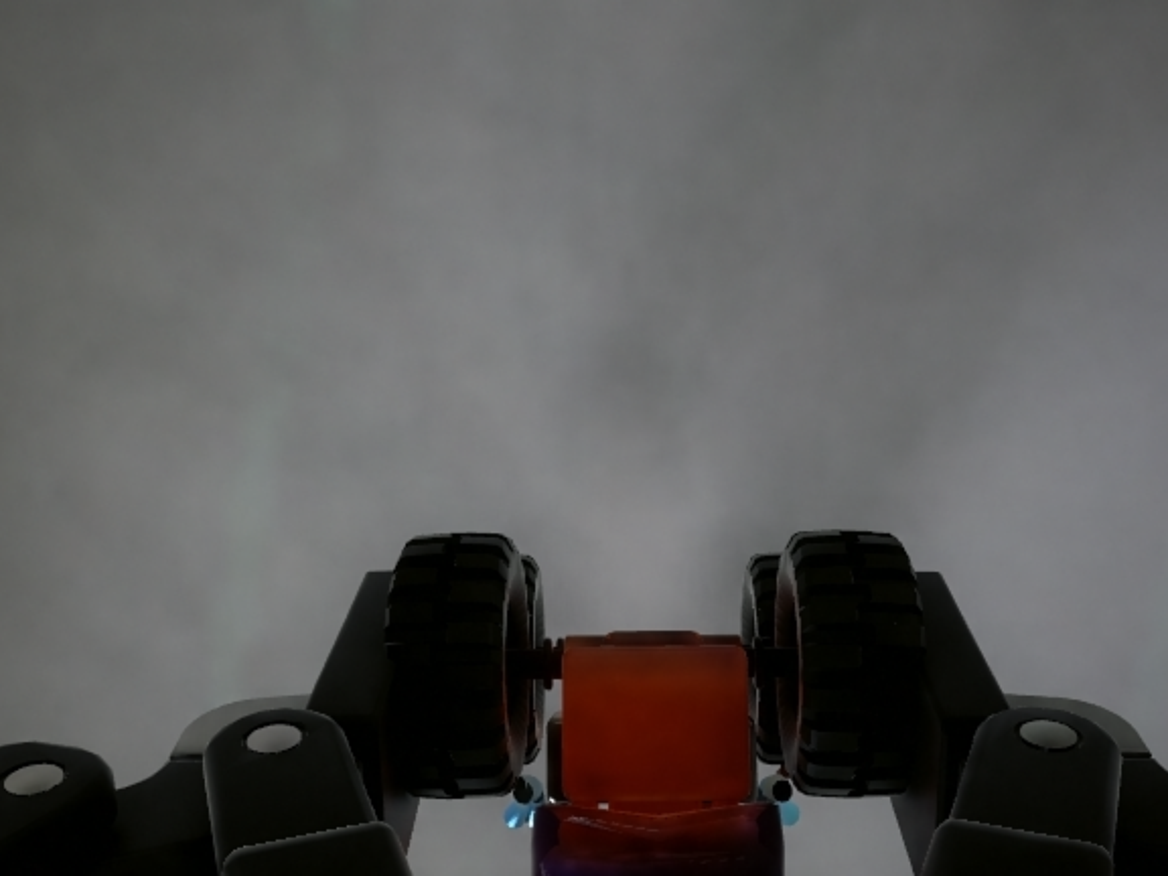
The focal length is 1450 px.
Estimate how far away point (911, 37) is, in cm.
21.7
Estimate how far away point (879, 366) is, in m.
0.226
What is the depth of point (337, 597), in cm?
23.3
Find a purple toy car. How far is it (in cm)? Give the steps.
Location: (724, 694)
Endpoints: (397, 706), (916, 701)
Apparent size = sqrt((916 - 397)**2 + (706 - 701)**2) = 519 px
True size ~ 5.0 cm
Depth = focal length * true size / apparent size = 1450 * 5.0 / 519 = 14.0 cm
